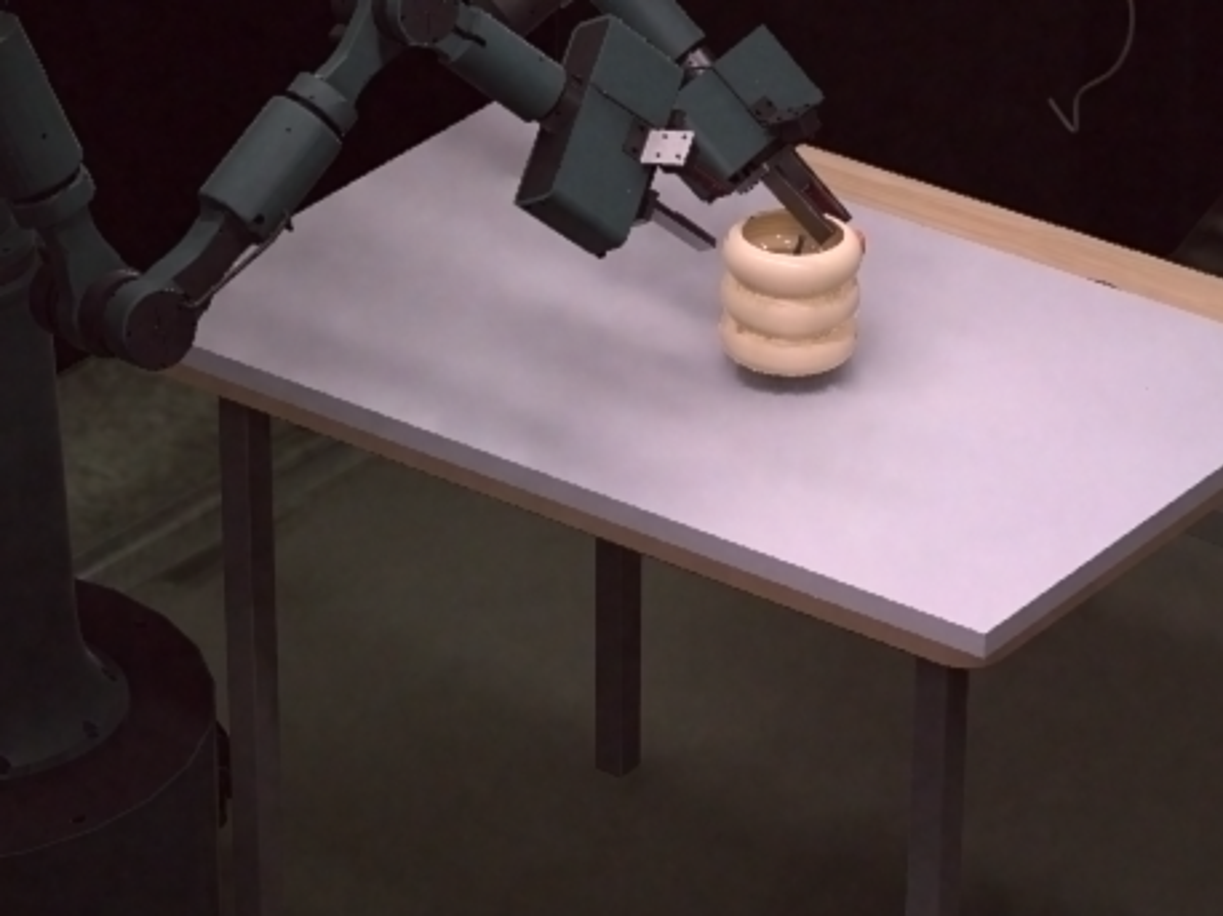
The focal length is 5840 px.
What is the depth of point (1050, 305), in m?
4.512
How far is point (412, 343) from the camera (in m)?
4.434
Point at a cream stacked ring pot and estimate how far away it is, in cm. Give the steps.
Location: (775, 316)
Edge pixels: (721, 286), (859, 299)
Span in the image = √((859 − 721)² + (299 − 286)²) = 139 px
Physical span ≈ 10.4 cm
Distance from the camera = focal length × physical span / span in the image = 5840 × 10.4 / 139 = 436.9 cm
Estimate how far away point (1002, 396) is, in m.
4.382
